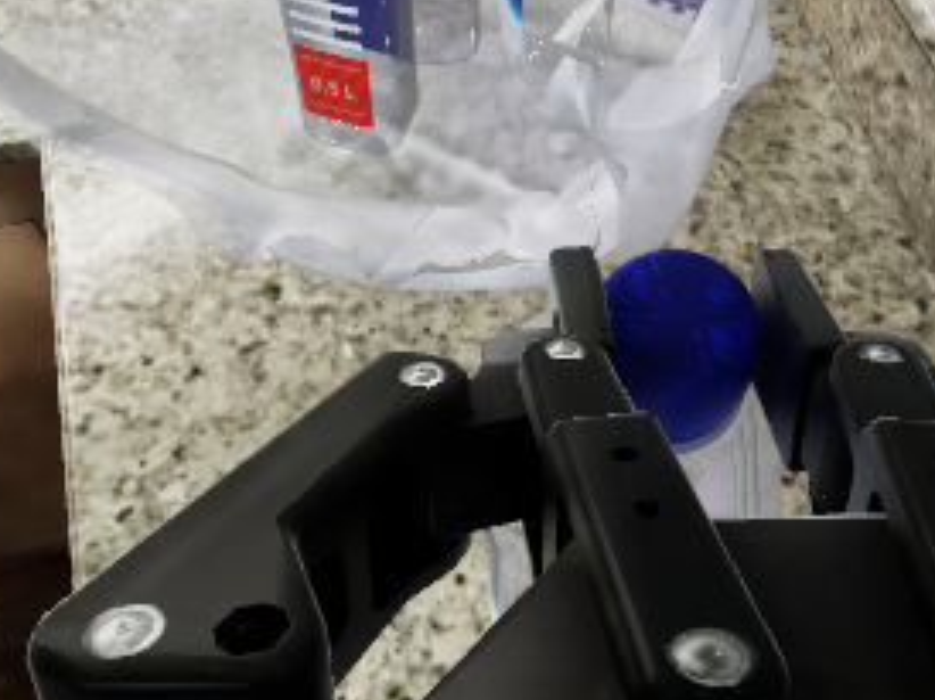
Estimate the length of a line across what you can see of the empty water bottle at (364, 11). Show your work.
Actual span: about 6.9 cm
Edge pixels: (280, 16), (415, 9)
Apparent span = sqrt((415 - 280)^2 + (16 - 9)^2) = 135 px
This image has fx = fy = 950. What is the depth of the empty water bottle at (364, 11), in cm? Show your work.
Distance from the camera = focal length * actual span / apparent span = 950 * 6.9 / 135 = 48.6 cm
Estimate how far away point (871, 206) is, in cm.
56.0
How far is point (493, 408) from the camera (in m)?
0.121
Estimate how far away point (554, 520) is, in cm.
10.2
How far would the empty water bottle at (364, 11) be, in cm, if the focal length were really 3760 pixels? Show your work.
Distance from the camera = focal length * actual span / apparent span = 3760 * 6.9 / 135 = 192.2 cm
